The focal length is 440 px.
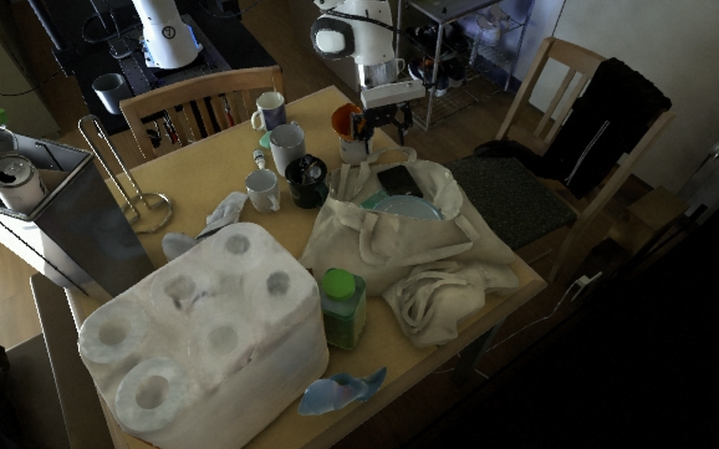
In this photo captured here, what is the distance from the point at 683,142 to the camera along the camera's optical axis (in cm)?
191.2

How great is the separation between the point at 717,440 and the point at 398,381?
1.406 m

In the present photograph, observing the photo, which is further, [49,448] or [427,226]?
[49,448]

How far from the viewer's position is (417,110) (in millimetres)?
2530

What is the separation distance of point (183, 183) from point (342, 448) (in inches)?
39.78

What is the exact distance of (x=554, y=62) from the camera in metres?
2.264

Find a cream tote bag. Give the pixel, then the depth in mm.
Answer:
[341,231], 944 mm

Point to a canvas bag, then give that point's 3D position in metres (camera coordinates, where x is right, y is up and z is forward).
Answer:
(436,285), at (0.146, -0.116, 0.842)

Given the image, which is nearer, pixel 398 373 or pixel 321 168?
pixel 398 373

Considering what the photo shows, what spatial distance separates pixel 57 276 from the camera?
90.9 cm

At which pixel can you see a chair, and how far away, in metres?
[162,95], 1.246 metres

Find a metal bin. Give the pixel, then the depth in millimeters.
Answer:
[108,253], 840 millimeters

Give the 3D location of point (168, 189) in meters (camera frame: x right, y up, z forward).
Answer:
(-0.502, 0.092, 1.151)

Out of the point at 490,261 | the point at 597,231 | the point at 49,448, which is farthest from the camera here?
the point at 597,231

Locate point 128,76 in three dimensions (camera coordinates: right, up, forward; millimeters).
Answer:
(-751, 482, 1419)

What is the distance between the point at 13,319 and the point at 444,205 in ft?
5.970

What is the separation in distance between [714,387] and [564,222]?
0.890 m

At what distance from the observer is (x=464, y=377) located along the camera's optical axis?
4.924ft

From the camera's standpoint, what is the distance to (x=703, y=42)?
5.510 feet

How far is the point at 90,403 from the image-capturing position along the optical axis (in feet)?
2.950

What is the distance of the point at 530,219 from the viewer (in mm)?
1470
